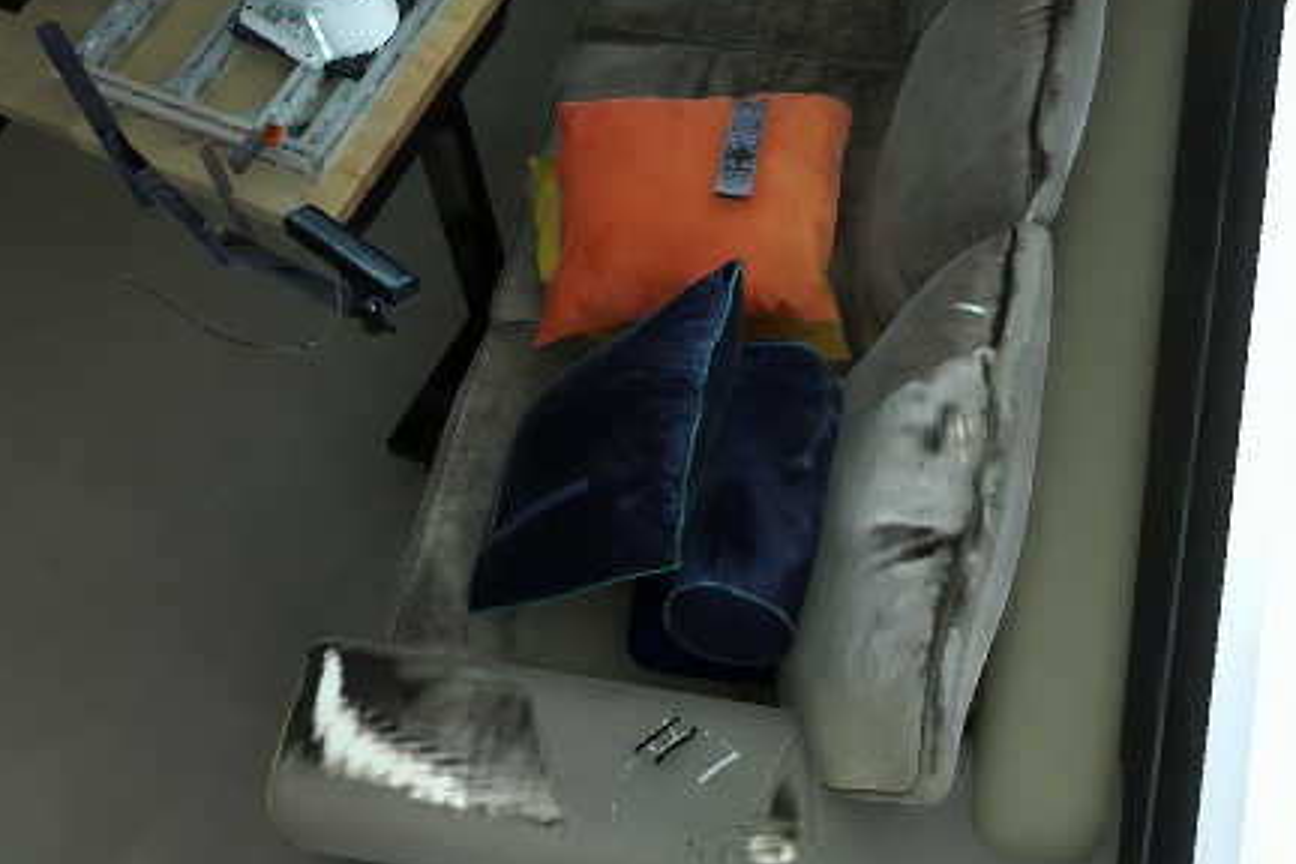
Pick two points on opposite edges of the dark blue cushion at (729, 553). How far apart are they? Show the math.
True size ≈ 43.9 cm
Opposite edges: (697, 677), (786, 339)
Size in pixels = sqrt((786 - 697)^2 + (677 - 339)^2) = 350 px
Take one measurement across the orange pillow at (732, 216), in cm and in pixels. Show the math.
True size ≈ 38.6 cm
Opposite edges: (558, 221), (836, 214)
Size in pixels = sqrt((836 - 558)^2 + (221 - 214)^2) = 278 px
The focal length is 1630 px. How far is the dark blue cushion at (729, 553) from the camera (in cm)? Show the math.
Depth = focal length * true size / size in pixels = 1630 * 43.9 / 350 = 204.4 cm
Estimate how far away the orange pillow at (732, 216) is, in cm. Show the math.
Depth = focal length * true size / size in pixels = 1630 * 38.6 / 278 = 226.3 cm
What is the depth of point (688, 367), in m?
1.967
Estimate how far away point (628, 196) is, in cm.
222.1
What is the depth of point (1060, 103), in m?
1.963
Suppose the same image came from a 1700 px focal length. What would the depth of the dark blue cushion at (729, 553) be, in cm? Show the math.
Depth = focal length * true size / size in pixels = 1700 * 43.9 / 350 = 213.2 cm
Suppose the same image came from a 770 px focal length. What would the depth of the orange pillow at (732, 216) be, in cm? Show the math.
Depth = focal length * true size / size in pixels = 770 * 38.6 / 278 = 106.9 cm
